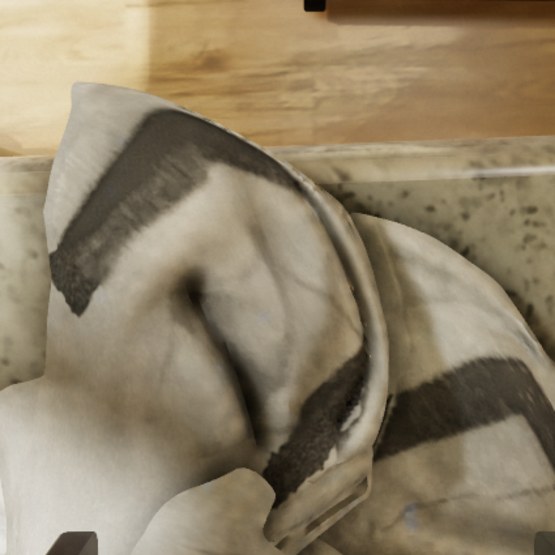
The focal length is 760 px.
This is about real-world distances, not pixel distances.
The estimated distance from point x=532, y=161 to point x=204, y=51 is 94.0 cm.
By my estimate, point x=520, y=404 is 20.9 cm from the camera.
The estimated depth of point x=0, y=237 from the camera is 22.9 cm.
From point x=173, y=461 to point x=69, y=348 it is 3.8 cm.
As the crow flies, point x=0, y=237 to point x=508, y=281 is 15.2 cm.
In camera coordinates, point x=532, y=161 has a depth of 22.3 cm.
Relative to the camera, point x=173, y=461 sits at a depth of 18.4 cm.
